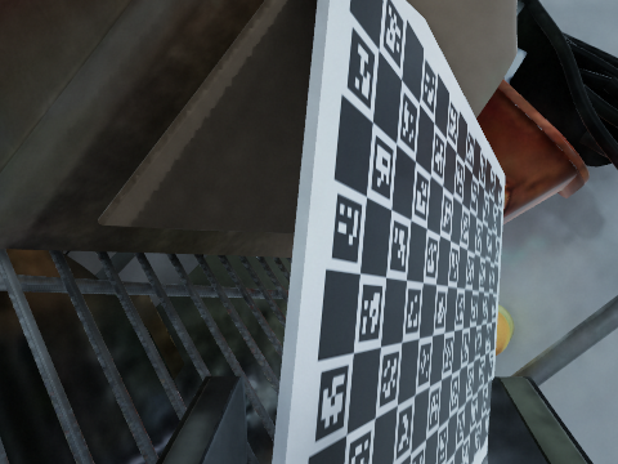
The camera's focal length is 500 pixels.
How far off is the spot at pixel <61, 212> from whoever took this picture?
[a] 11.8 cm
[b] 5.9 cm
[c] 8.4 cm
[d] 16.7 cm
[d]
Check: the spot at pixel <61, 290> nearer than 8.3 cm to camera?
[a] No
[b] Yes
[a]
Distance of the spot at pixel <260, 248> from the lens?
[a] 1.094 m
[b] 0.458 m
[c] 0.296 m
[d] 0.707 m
[c]
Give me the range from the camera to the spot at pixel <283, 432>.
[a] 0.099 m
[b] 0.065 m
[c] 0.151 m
[a]
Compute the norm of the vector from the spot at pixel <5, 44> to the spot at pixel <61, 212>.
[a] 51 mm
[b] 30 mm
[a]
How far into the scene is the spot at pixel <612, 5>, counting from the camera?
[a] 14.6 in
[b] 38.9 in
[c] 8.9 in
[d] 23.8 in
[d]
